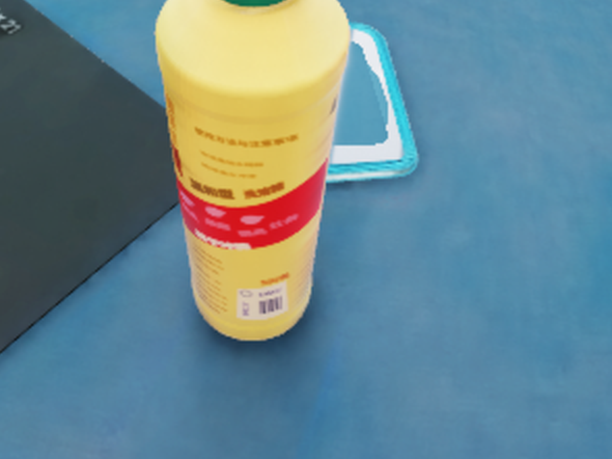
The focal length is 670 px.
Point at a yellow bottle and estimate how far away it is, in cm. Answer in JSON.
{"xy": [262, 133], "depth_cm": 20.3}
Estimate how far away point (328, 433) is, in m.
0.306
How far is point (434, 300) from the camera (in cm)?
35.8
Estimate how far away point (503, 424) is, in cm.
31.3
